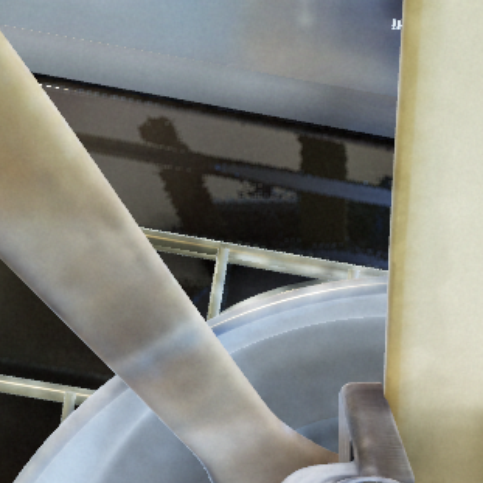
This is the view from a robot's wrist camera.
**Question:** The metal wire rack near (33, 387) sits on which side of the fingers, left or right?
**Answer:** left

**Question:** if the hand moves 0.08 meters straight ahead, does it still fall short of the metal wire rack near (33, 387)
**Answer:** yes

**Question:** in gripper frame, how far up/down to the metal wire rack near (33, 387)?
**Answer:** 0.053 meters down

